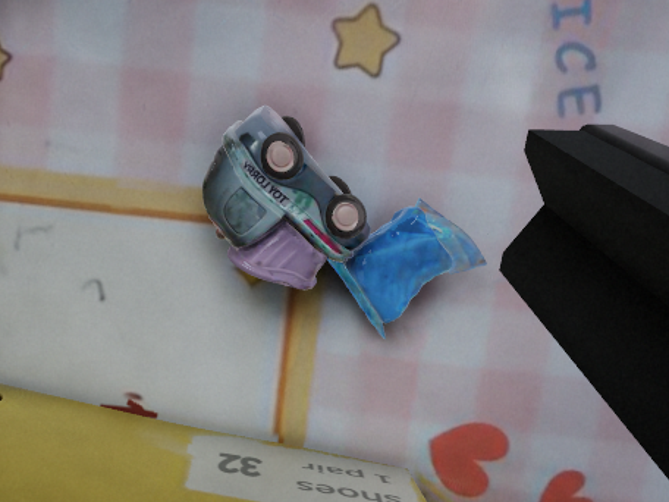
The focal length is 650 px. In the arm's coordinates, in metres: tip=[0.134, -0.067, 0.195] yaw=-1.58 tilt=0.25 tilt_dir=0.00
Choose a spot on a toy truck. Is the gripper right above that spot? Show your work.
Toy truck: at (251, 169)
Going straight down, the gripper lands at: (241, 150)
Offset right in the image ≈ 0.004 m
Offset up in the image ≈ -0.006 m
Image right, in the arm's axes = (cos(yaw), sin(yaw)) = (cos(-1.58), sin(-1.58)) = (-0.009, -1.000)
Image up, in the arm's axes = (-sin(yaw), cos(yaw)) = (1.000, -0.009)
Move = offset right · image right + offset up · image up = 0.004 · (-0.009, -1.000) + (-0.006) · (1.000, -0.009) = (-0.006, -0.004) m
Target = tip + move = (0.134, -0.067) + (-0.006, -0.004) = (0.128, -0.071) m
Length of the move = √((-0.006)² + (-0.004)²) = 0.007 m
Lined up (within 0.02 m)? 0.007 < 0.02, so yes
